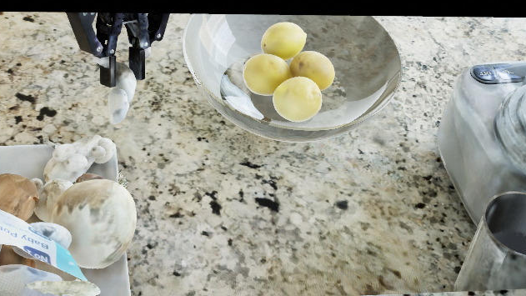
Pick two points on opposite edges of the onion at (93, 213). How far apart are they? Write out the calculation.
Physical size ≈ 9.3 cm
Edge pixels: (84, 181), (109, 265)
Size in pixels = sqrt((109 - 84)^2 + (265 - 181)^2) = 88 px
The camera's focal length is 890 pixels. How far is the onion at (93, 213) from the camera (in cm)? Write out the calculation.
Distance from the camera = focal length * physical size / size in pixels = 890 * 9.3 / 88 = 94.1 cm
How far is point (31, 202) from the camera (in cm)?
100.8
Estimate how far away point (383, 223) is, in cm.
110.3
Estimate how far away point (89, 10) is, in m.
0.605
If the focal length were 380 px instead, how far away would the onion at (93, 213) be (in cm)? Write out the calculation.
Distance from the camera = focal length * physical size / size in pixels = 380 * 9.3 / 88 = 40.2 cm
